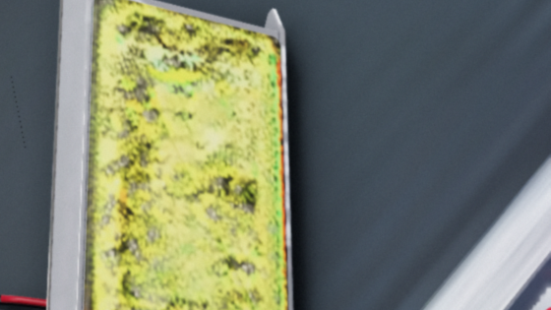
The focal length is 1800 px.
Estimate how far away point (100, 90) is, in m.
0.423
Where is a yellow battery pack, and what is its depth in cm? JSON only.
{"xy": [183, 203], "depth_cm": 41.9}
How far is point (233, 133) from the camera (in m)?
0.435
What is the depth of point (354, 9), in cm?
47.9
